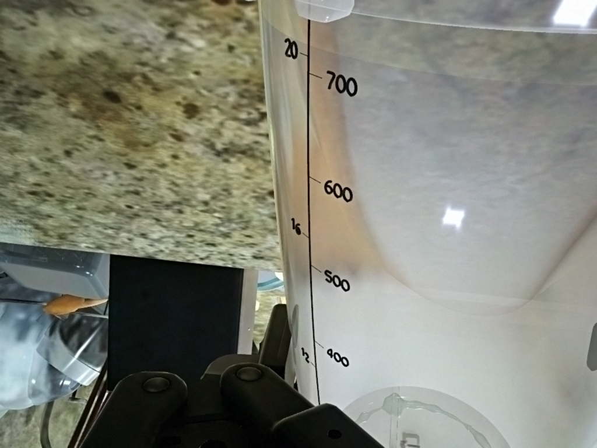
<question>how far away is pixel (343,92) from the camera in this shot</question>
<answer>7.5 cm from the camera.</answer>
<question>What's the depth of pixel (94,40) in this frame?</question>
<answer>21.4 cm or so.</answer>
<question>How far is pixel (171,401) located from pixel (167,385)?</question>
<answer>It's about 0.5 cm.</answer>
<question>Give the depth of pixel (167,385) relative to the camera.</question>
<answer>10.9 cm from the camera.</answer>
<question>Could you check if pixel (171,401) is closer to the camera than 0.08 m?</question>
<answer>no</answer>
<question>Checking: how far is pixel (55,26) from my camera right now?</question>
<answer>Close to 20.9 cm.</answer>
